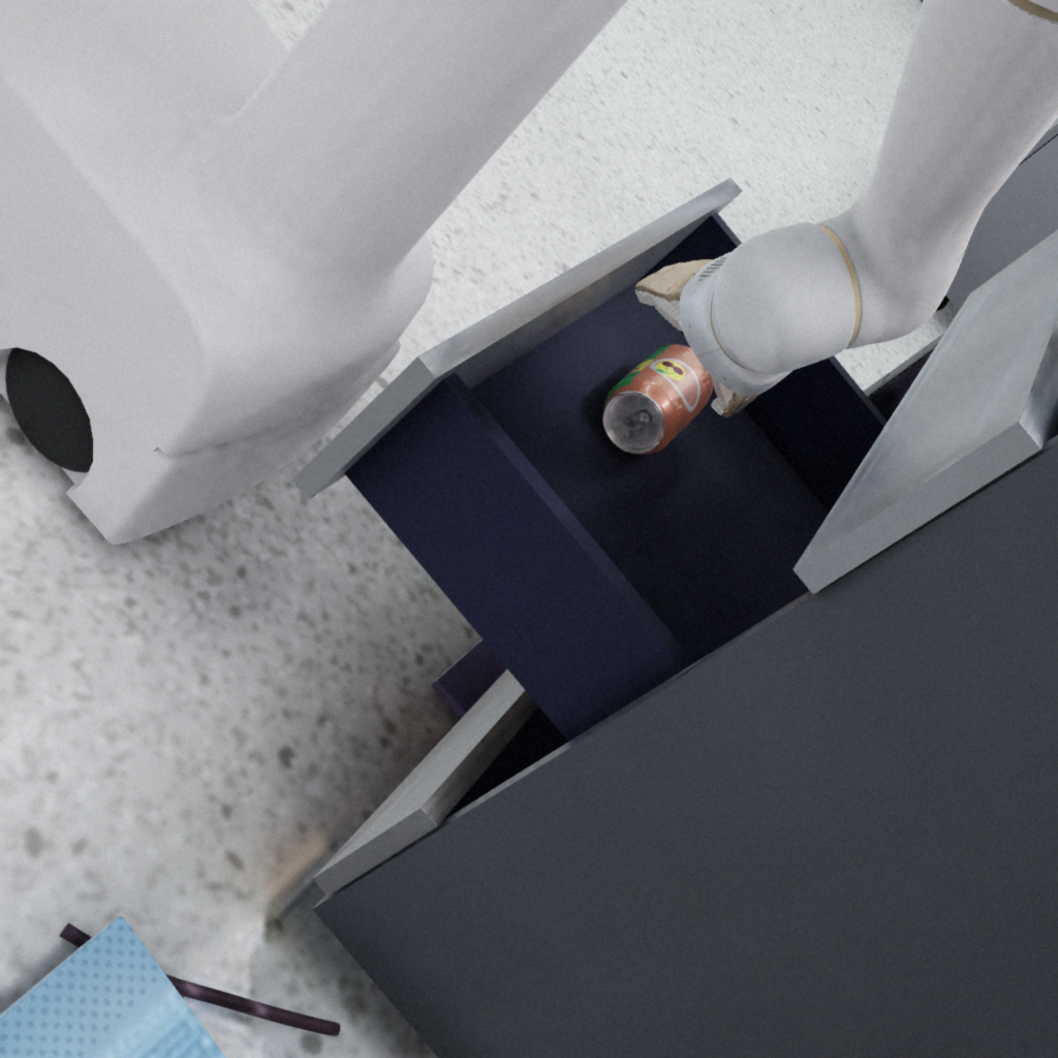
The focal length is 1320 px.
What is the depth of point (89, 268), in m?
1.032
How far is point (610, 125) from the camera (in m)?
2.407
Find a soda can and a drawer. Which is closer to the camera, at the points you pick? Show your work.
Soda can: at (653, 412), depth ≈ 107.5 cm
Drawer: at (958, 394), depth ≈ 82.3 cm
Comparison: 82.3 < 107.5
Closer to the camera: drawer
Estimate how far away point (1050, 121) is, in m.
0.586
